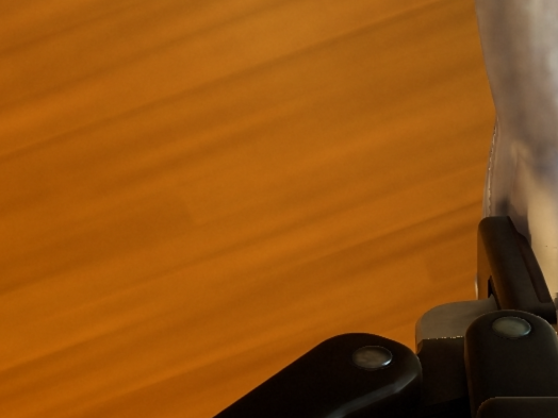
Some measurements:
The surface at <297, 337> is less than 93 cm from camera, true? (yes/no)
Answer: No
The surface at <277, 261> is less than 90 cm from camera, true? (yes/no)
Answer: No
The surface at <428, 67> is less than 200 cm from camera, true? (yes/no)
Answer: Yes
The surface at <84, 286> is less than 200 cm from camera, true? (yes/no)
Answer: Yes
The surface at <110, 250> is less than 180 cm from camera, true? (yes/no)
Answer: Yes
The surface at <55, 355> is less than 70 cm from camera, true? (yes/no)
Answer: No
